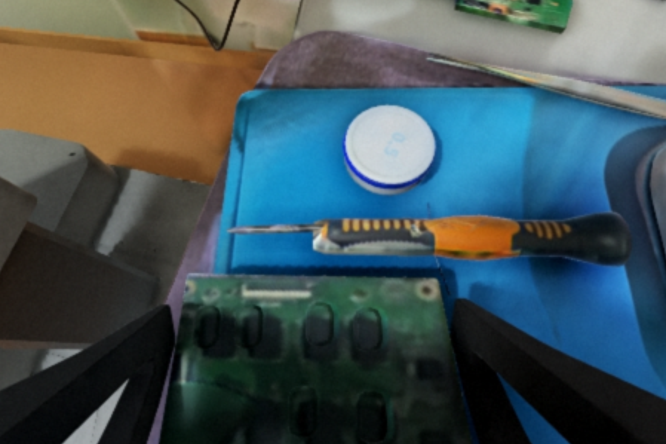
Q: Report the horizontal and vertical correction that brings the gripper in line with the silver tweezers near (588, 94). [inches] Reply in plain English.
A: In the plane normal to the approach direction, the tool must move to align with the silver tweezers near (588, 94) by 4.4 inches right and 2.1 inches up.
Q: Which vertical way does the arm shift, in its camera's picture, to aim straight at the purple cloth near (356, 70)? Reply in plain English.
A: For the jaws to point directly at the purple cloth near (356, 70), the camera frame direction is up.
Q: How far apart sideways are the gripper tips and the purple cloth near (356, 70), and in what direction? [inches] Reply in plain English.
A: The sideways correction needed to align the end effector with the purple cloth near (356, 70) is 0.8 inches right.
